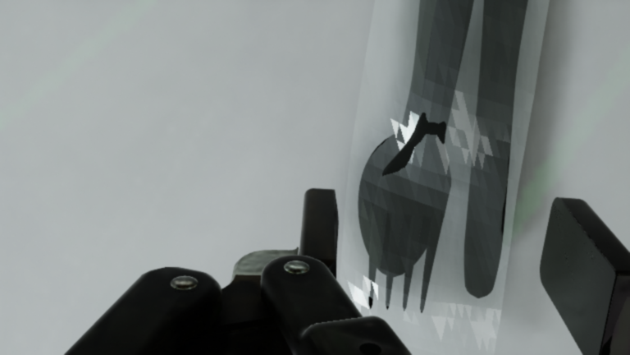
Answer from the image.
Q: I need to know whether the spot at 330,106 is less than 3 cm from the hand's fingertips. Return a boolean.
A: false
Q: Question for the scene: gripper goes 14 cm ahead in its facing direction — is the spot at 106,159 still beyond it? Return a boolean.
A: false
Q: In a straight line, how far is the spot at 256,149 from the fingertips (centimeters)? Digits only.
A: 8.5
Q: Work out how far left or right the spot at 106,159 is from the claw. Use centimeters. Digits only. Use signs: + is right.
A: -9.9
